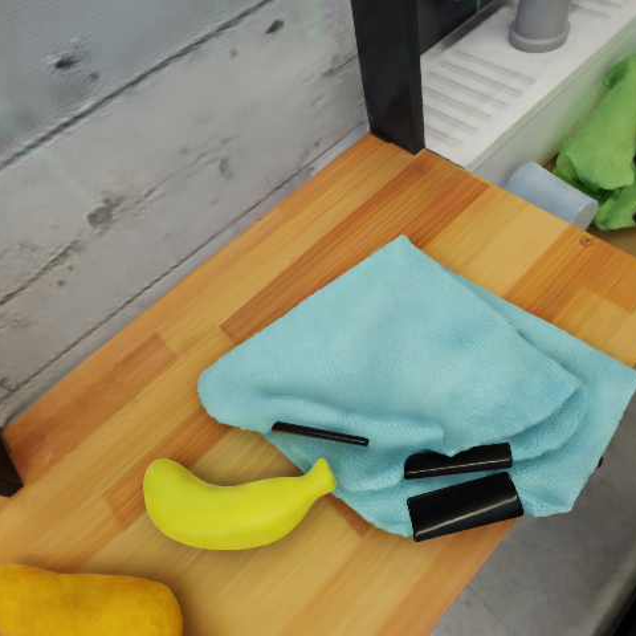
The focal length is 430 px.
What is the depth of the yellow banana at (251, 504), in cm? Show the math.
Physical size ≈ 7.7 cm
Endpoints: (146, 504), (312, 504)
Apparent size = 312 − 146 = 166 px
Distance from the camera = focal length × physical size ÷ apparent size = 430 × 7.7 ÷ 166 = 19.9 cm
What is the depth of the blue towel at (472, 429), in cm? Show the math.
Physical size ≈ 17.2 cm
Endpoints: (281, 318), (580, 492)
Apparent size = √((580 − 281)² + (492 − 318)²) = 346 px
Distance from the camera = focal length × physical size ÷ apparent size = 430 × 17.2 ÷ 346 = 21.4 cm
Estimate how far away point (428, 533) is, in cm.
18.9
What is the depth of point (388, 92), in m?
0.300
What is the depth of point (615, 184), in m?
0.359
